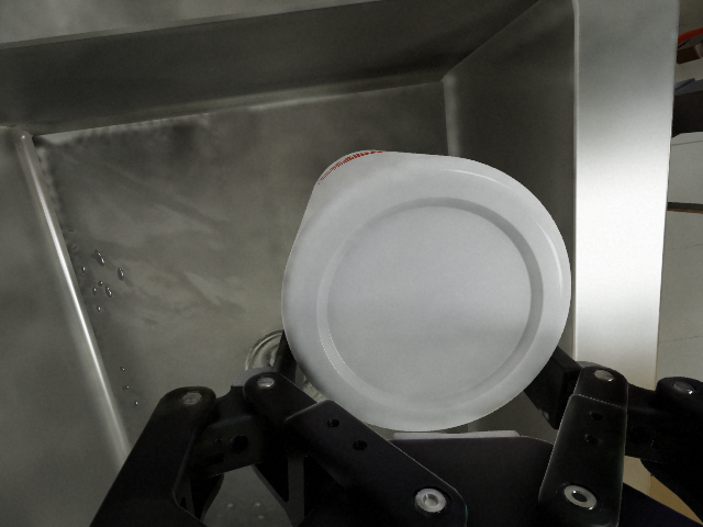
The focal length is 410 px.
Compare the depth of the white water bottle at (381, 255) and point (3, 433). Which is farther?
Point (3, 433) is further.
distance camera point (113, 461)
Answer in m.
Its depth is about 0.592 meters.
Give the depth of point (447, 255) relative to the camera. Answer in m.
Maybe 0.121 meters.
how far away is point (26, 17) from the camera in this shot
Answer in m.
Looks like 0.260 meters.
distance camera point (142, 86)
Answer in m.
About 0.393 meters.
I'm wondering how far point (447, 255) is from point (235, 422). Answer in m.
Approximately 0.074 meters.
point (190, 439) further than 0.05 meters from cam
Yes.
Would you say point (235, 422) sits under 0.2 meters away from the camera?
Yes.
